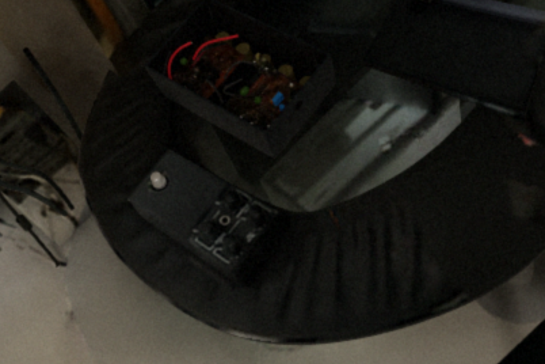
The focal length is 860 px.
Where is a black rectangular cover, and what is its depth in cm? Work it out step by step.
Position in the image: (498, 64)
Edges: (386, 16), (539, 67)
Size in pixels = sqrt((539 - 386)^2 + (67 - 16)^2) = 161 px
Actual size: about 14.3 cm
Depth = focal length * actual size / size in pixels = 860 * 14.3 / 161 = 76.4 cm
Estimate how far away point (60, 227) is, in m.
1.31
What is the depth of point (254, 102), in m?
0.75
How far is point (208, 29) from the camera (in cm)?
82.3
